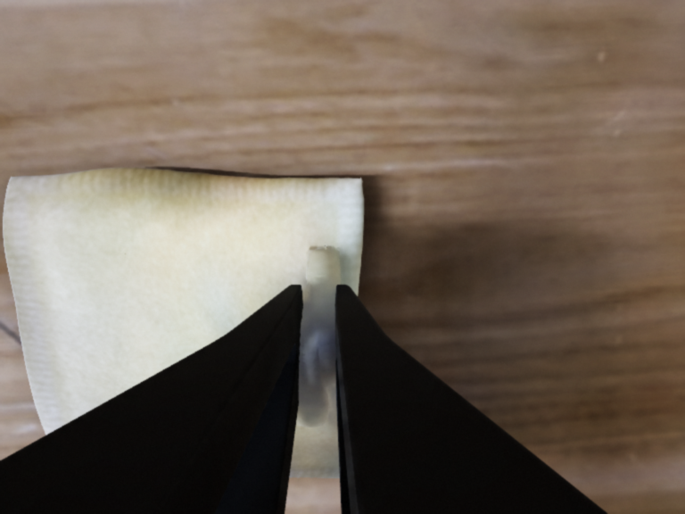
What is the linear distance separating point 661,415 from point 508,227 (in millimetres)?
85

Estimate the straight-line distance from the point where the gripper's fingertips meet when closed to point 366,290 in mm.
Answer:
33

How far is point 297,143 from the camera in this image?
0.12 m

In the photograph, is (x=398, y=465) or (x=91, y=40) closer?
(x=398, y=465)

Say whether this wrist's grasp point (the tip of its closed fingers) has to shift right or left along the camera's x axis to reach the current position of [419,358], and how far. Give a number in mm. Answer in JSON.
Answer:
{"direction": "right", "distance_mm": 32}

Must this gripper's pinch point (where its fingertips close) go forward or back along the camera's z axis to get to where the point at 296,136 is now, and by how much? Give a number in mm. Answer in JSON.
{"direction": "forward", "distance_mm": 28}

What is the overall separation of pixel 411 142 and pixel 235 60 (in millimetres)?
65

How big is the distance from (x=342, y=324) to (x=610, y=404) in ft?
0.39

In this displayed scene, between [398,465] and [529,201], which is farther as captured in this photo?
[529,201]

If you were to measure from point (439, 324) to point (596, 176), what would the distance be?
0.240ft

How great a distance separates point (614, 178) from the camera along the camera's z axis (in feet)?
0.39

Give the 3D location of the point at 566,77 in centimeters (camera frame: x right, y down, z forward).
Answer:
(7.5, -6.0, 11.7)

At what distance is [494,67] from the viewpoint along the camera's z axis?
11.7 centimetres

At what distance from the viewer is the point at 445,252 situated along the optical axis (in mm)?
119

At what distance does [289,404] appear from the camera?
0.07 m

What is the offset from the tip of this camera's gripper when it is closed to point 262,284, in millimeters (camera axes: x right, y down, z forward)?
(-16, -5, 7)

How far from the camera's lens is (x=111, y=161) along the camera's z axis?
11.7 centimetres

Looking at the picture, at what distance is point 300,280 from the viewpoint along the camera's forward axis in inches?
3.58

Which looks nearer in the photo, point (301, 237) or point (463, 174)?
point (301, 237)

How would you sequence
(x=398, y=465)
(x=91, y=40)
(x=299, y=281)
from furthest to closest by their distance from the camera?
(x=91, y=40)
(x=299, y=281)
(x=398, y=465)

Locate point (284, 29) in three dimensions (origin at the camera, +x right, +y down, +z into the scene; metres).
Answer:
(-0.019, -0.075, 0.116)

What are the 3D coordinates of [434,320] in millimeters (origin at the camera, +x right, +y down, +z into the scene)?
(32, 22, 119)

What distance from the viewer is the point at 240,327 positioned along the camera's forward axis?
0.06 m

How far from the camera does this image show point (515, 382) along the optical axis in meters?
0.12

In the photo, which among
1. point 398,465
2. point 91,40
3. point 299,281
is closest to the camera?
point 398,465

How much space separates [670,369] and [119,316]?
0.18 metres

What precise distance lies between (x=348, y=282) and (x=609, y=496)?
0.406 ft
